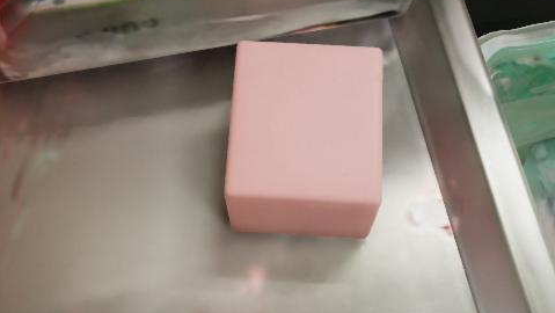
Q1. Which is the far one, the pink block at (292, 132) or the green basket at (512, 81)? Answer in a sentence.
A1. Of the pink block at (292, 132) and the green basket at (512, 81), the camera is farther from the green basket.

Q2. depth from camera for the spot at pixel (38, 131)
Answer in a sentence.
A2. Measured from the camera, the spot at pixel (38, 131) is 47.2 cm away.

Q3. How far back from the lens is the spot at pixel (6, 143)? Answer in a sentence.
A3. The distance between the lens and the spot at pixel (6, 143) is 46.9 cm.

